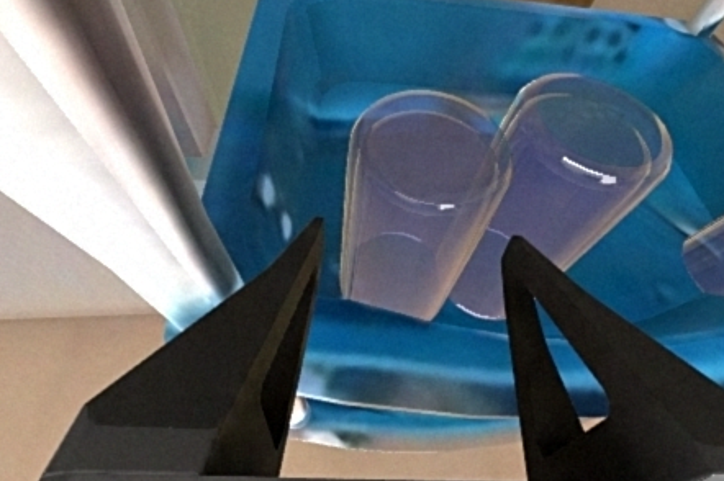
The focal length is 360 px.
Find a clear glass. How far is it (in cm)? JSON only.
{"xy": [456, 174], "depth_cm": 12.6}
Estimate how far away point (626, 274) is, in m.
0.263
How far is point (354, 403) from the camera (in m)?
0.133
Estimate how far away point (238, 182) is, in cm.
17.6
